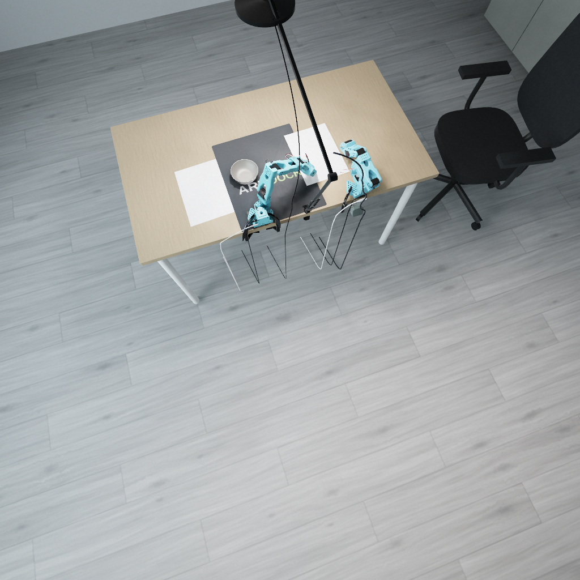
farther from viewpoint the point at column 358, row 287 vs the metal bowl at pixel column 244, row 167: The point at column 358, row 287.
sensor-to-point at column 322, row 46 distance: 2.88 metres.
3D distance between the metal bowl at pixel column 244, row 167 and the point at column 43, row 312: 1.57 metres.
the point at column 165, row 357 distance from lens: 2.03 metres.
depth to the point at column 43, row 312: 2.12 metres.
